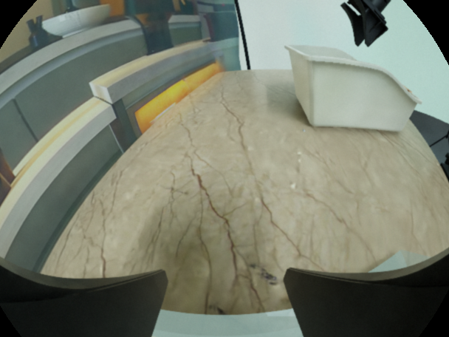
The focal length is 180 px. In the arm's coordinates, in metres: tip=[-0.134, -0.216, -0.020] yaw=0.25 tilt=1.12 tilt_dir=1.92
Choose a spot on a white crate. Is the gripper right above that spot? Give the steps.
White crate: at (357, 100)
Spot straight below the gripper: (239, 291)
Error right in the picture ≈ 0.233 m
Error up in the picture ≈ 0.220 m
Picture right, in the arm's axes = (cos(yaw), sin(yaw)) = (cos(0.25), sin(0.25)) = (0.969, 0.247)
Picture up, in the arm's axes = (-sin(yaw), cos(yaw)) = (-0.247, 0.969)
Move = error right × picture right + error up × picture up = 0.233 × (0.969, 0.247) + 0.220 × (-0.247, 0.969) = (0.171, 0.271) m
Target = tip + move = (-0.134, -0.216) + (0.171, 0.271) = (0.037, 0.055) m
Length of the move = √(0.171² + 0.271²) = 0.320 m
Lined up (within 0.02 m)? 0.320 ≥ 0.02, so no
